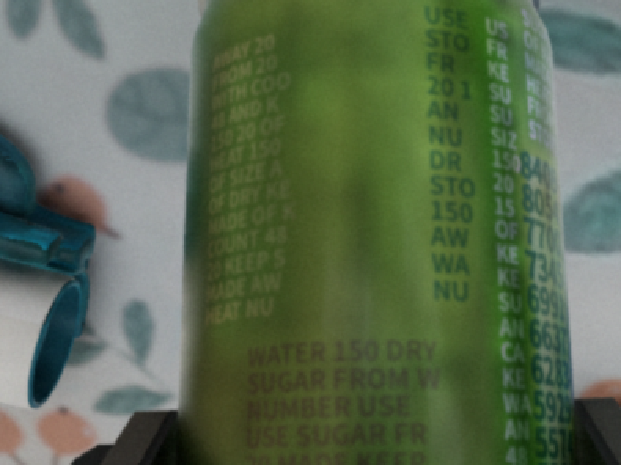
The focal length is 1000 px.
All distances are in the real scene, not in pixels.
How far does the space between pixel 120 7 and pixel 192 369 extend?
0.188m

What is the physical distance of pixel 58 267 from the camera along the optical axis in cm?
31.0

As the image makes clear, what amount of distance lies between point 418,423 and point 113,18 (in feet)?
0.698

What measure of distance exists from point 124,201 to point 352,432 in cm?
21.7

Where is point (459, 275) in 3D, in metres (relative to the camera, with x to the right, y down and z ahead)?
(0.019, 0.005, 0.124)

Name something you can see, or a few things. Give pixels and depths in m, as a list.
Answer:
- green can (360, 406): 0.118 m

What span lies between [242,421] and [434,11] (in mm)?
59

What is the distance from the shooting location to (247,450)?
12.3cm

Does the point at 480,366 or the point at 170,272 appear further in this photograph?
the point at 170,272

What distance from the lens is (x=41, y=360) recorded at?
0.334 m

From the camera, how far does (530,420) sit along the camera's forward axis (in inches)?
4.89

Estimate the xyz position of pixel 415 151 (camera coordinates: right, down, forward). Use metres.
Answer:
(0.013, -0.010, 0.126)

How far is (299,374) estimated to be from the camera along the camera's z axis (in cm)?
12.1

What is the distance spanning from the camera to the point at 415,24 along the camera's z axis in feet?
0.429

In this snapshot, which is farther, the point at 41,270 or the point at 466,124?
the point at 41,270

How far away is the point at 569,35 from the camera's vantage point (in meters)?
0.284

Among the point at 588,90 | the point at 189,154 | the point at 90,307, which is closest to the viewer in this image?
the point at 189,154

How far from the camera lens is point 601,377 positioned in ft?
1.074
